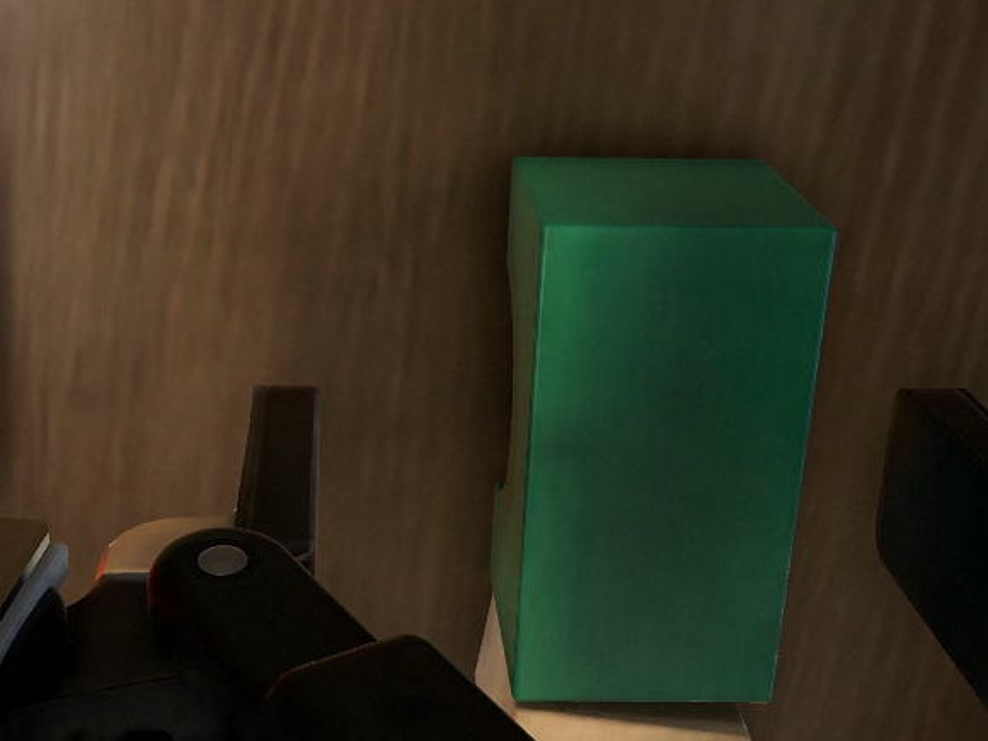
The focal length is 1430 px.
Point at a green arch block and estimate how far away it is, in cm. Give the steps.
Location: (643, 435)
Edge pixels: (646, 701), (676, 158)
Span in pixels = √((676 - 646)² + (701 - 158)²) = 544 px
Real span ≈ 6.4 cm
Distance = focal length × real span / span in pixels = 1430 × 6.4 / 544 = 16.8 cm
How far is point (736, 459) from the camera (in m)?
0.158
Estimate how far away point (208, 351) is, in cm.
18.5
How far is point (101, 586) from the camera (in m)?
0.123
